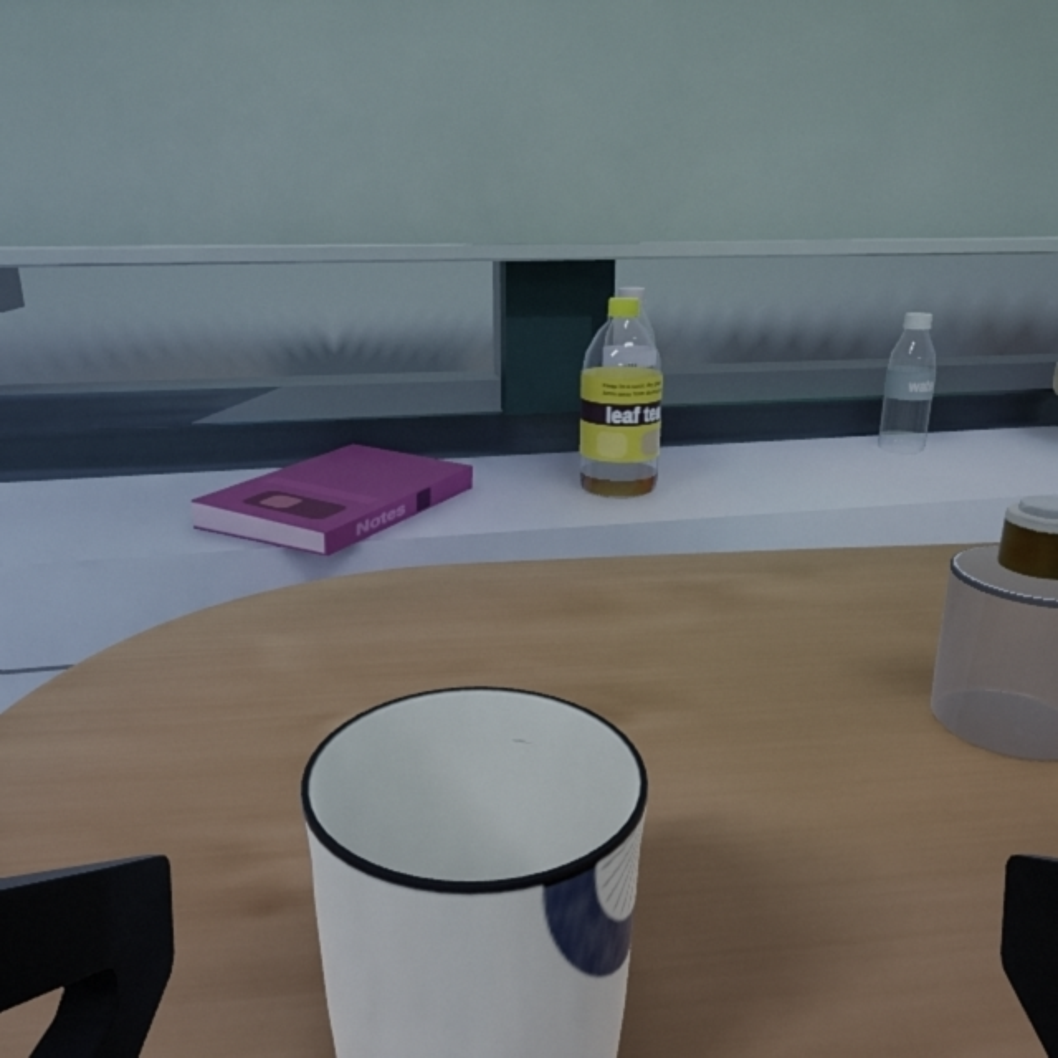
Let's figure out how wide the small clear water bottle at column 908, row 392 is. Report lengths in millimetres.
About 55 mm, judging by the image.
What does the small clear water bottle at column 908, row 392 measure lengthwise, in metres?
Approximately 0.172 m.
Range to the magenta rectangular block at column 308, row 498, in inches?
Estimated at 34.2 in.
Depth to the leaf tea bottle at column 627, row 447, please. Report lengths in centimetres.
Around 93.3 cm.
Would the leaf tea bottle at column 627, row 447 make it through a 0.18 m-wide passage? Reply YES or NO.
YES
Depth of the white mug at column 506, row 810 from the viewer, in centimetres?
Somewhere near 25.7 cm.
